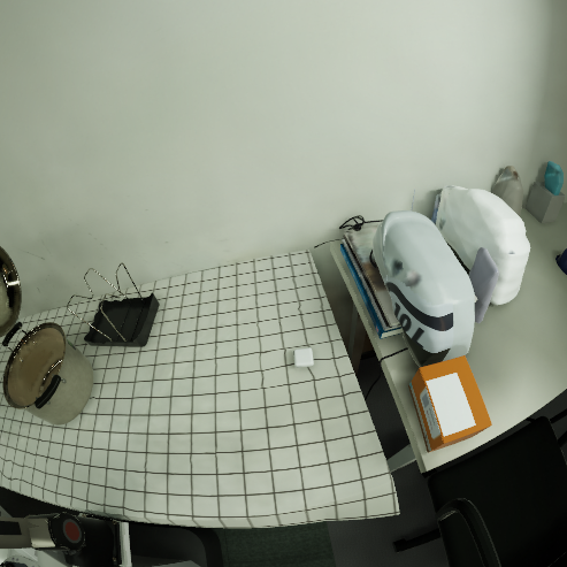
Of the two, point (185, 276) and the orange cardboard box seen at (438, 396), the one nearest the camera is the orange cardboard box seen at (438, 396).
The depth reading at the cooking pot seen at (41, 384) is 0.543 m.
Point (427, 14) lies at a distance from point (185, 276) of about 0.886 m.
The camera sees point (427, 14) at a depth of 0.370 m.
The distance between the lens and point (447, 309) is 0.422 m.
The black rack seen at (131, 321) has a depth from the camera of 0.665 m.
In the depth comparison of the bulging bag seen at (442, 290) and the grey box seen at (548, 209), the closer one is the bulging bag.
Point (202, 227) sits 0.674 m from the camera.
